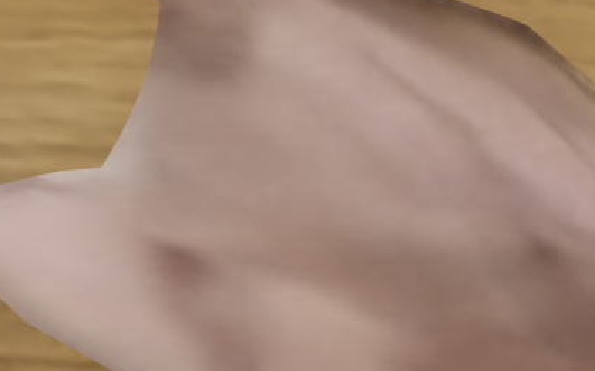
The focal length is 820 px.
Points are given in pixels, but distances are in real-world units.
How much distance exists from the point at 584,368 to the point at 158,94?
3.9 centimetres

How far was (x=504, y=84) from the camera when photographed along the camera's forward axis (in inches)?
2.51

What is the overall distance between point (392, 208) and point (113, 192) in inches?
1.03

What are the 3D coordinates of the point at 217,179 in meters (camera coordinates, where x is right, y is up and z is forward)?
(-0.006, 0.000, 0.066)

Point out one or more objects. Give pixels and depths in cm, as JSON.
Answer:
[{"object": "pink cloth", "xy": [441, 203], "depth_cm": 5.6}]

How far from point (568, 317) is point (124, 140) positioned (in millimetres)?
38

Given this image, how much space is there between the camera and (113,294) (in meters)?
0.078

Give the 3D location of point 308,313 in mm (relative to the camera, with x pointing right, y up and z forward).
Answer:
(1, -10, 64)

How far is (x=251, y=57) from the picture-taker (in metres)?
0.065

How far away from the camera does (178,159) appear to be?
6.8 cm

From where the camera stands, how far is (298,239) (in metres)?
0.062

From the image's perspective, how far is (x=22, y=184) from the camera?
0.080m

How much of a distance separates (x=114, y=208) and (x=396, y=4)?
0.029 meters

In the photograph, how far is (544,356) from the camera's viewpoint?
0.055 metres

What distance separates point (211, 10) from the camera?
0.069m
